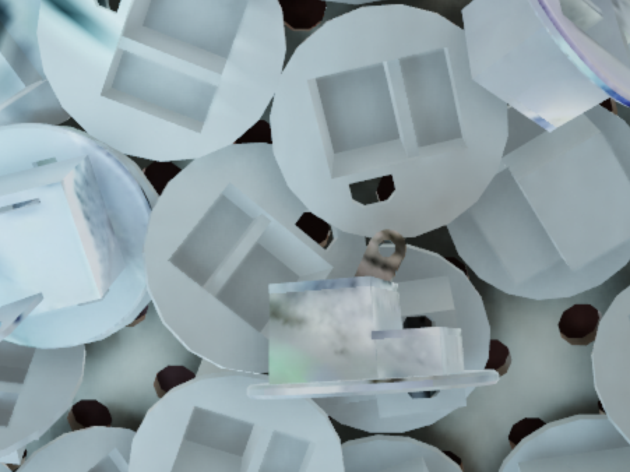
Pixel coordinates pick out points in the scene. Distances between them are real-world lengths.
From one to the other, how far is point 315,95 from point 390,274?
28 millimetres

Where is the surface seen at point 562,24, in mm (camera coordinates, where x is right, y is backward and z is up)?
(30, -113, 26)

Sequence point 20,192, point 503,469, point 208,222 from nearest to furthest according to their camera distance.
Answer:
point 20,192 → point 208,222 → point 503,469

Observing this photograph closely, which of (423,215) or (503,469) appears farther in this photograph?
(503,469)

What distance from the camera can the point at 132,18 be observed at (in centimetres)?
13.3

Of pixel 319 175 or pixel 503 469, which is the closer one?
pixel 319 175

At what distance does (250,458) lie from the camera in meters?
0.153

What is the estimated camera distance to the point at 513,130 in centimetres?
14.5

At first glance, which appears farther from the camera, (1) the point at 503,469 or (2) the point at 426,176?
(1) the point at 503,469

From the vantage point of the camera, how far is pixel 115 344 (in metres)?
0.163

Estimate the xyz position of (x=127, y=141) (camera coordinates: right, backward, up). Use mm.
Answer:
(-26, -135, 13)

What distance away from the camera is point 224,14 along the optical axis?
14.1 centimetres

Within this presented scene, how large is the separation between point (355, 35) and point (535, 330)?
6.2 cm

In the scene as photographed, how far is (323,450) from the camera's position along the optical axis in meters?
0.149

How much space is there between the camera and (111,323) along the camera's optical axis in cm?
14.1

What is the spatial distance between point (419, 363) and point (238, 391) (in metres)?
0.039

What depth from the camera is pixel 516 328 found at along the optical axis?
16.0cm

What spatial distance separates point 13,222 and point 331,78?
0.166 feet

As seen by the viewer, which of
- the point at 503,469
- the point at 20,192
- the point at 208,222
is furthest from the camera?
the point at 503,469

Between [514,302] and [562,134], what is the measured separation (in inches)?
1.28

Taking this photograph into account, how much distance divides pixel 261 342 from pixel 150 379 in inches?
1.43

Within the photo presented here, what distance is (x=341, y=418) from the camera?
0.161 m

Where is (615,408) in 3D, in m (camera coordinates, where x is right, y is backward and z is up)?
(0.046, -0.145, -0.026)
